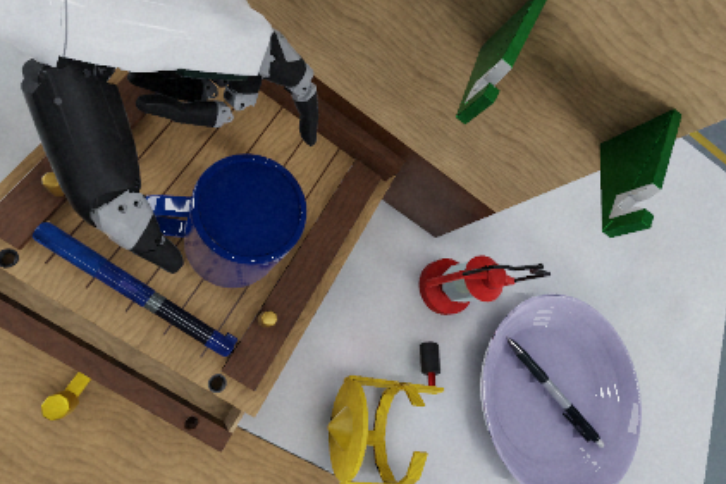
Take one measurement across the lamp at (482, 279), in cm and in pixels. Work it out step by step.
Physical size ~ 4.0 cm
Edges: (475, 256), (490, 301)
Apparent size = sqrt((490 - 475)**2 + (301 - 256)**2) = 47 px
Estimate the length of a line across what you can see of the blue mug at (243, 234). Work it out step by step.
Physical size ~ 7.6 cm
Edges: (209, 167), (264, 275)
Apparent size = sqrt((264 - 209)**2 + (275 - 167)**2) = 121 px
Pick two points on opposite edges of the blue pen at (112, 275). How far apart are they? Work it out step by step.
Physical size ~ 15.0 cm
Edges: (36, 228), (233, 349)
Apparent size = sqrt((233 - 36)**2 + (349 - 228)**2) = 231 px
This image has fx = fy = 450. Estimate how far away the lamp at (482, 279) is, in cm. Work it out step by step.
Distance = focal length * physical size / apparent size = 450 * 4.0 / 47 = 38.3 cm
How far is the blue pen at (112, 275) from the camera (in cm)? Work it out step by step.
Distance = focal length * physical size / apparent size = 450 * 15.0 / 231 = 29.2 cm
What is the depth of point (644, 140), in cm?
23.3
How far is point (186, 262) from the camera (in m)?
0.328
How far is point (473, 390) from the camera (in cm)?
44.4
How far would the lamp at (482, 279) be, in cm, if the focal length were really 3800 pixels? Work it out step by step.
Distance = focal length * physical size / apparent size = 3800 * 4.0 / 47 = 323.4 cm
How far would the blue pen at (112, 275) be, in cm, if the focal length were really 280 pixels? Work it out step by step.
Distance = focal length * physical size / apparent size = 280 * 15.0 / 231 = 18.2 cm
